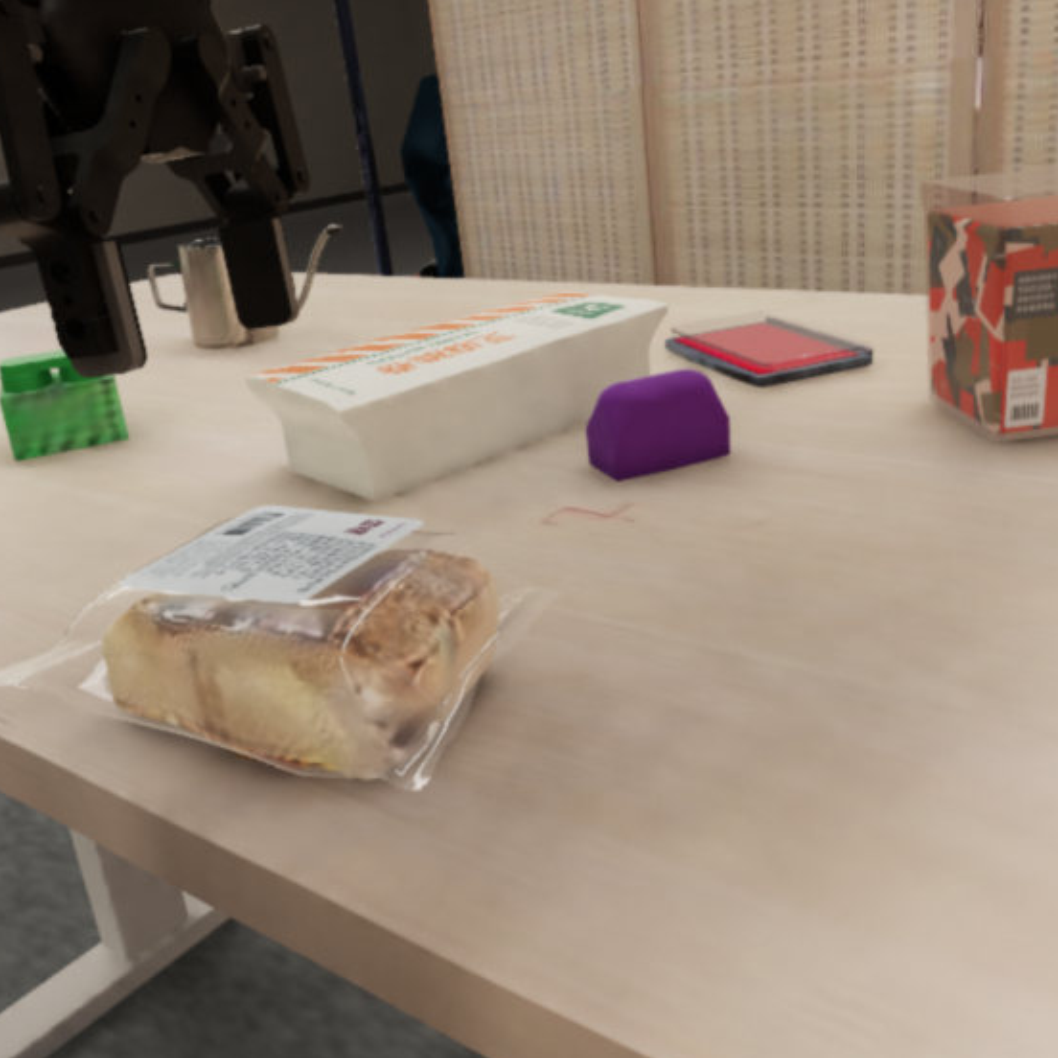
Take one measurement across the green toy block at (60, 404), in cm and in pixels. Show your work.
Real size ≈ 5.8 cm
Edge pixels: (50, 350), (69, 450)
Apparent size = √((69 − 50)² + (450 − 350)²) = 102 px
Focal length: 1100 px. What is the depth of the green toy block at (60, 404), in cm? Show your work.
Distance = focal length × real size ÷ apparent size = 1100 × 5.8 ÷ 102 = 62.5 cm
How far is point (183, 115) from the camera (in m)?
0.350
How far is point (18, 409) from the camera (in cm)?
62.5
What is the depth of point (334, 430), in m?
0.518
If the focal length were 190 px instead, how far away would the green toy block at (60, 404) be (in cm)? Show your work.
Distance = focal length × real size ÷ apparent size = 190 × 5.8 ÷ 102 = 10.8 cm
